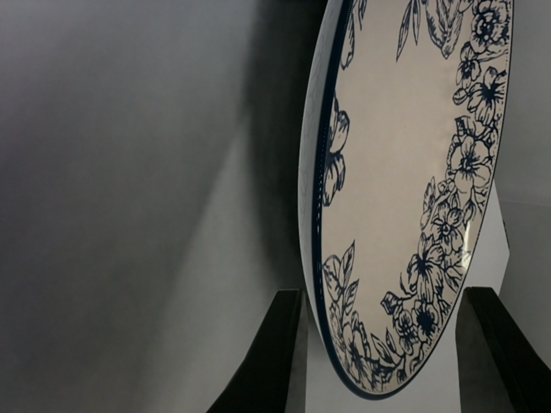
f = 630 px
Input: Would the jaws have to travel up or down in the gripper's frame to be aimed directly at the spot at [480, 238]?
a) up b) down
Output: b
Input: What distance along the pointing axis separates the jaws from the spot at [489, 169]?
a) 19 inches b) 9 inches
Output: b
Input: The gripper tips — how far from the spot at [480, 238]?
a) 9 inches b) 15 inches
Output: b
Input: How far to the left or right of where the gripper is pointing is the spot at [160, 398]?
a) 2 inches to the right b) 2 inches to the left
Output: b
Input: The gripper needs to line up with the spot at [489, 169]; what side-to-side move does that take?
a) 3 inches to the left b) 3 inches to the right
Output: b
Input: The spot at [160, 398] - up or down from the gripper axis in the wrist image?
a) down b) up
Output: a
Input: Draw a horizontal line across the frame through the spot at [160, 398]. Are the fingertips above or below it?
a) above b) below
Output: a
